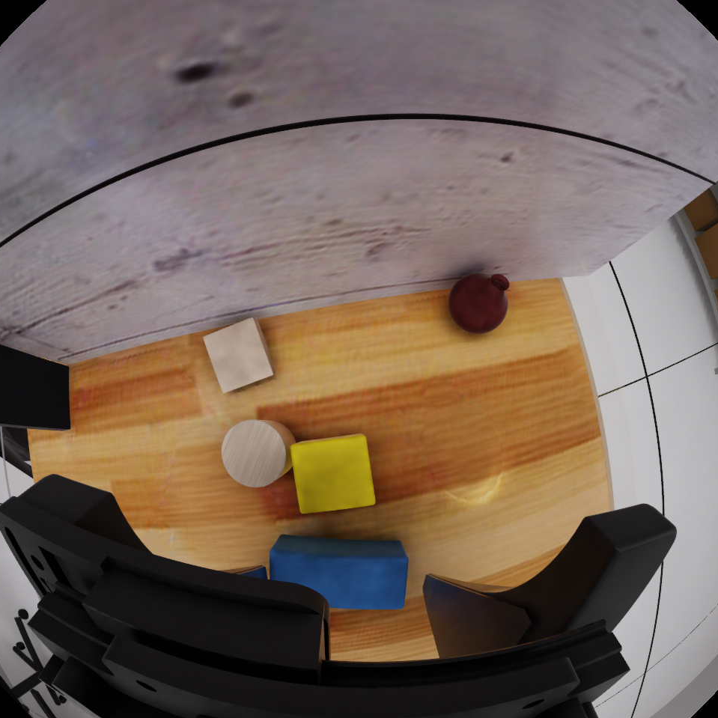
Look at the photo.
Operator: In the actual world, the yellow cube block at pixel (320, 468) is how far from pixel (156, 542)?
a. 12.4 centimetres b. 8.2 centimetres
Robot: a
Operator: How far off is the beige wooden cylinder at pixel (256, 445) from the blue rectangular block at pixel (295, 556)?
a. 8.5 centimetres b. 13.4 centimetres c. 5.5 centimetres d. 20.9 centimetres
Robot: c
Operator: Determine the distance from the dark red rounded bulb at pixel (469, 305) to the beige block at pixel (239, 368).
a. 2.9 centimetres b. 11.8 centimetres c. 23.7 centimetres d. 5.9 centimetres
Robot: b
Operator: How far is the dark red rounded bulb at pixel (469, 305) from me, looking through this camera?
a. 27.3 centimetres b. 8.6 centimetres c. 15.3 centimetres d. 48.7 centimetres
Robot: c
Operator: What distance is there between pixel (447, 141) and pixel (276, 441)?
a. 12.8 centimetres b. 18.8 centimetres
Robot: a
Operator: does the yellow cube block at pixel (320, 468) exceed 30 centimetres in distance from the camera
a. No b. Yes
Robot: a
Operator: Please tell me the depth of the blue rectangular block at pixel (295, 556) as seen from the camera.
a. 13.0 centimetres b. 28.0 centimetres
Robot: a
Operator: Which sits further from the lens, pixel (543, 187) or pixel (276, 441)?
a. pixel (276, 441) b. pixel (543, 187)
Robot: a
